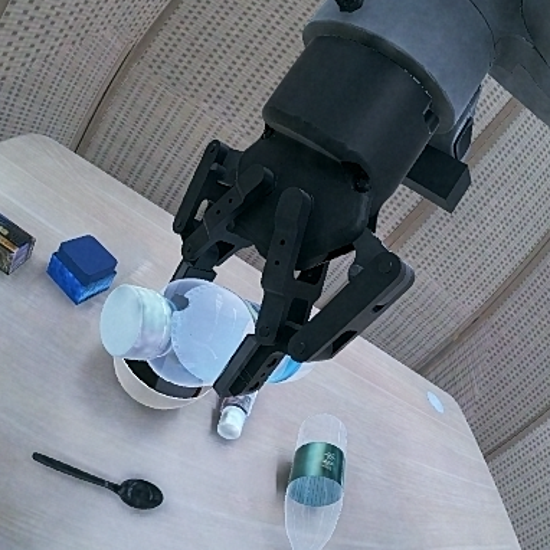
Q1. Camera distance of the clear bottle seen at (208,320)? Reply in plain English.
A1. The photo places the clear bottle seen at (208,320) at a depth of 15.7cm.

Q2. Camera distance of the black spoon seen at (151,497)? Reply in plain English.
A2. The photo places the black spoon seen at (151,497) at a depth of 26.1cm.

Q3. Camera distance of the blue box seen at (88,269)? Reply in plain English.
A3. The photo places the blue box seen at (88,269) at a depth of 37.1cm.

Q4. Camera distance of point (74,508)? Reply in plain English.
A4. The photo places point (74,508) at a depth of 21.2cm.

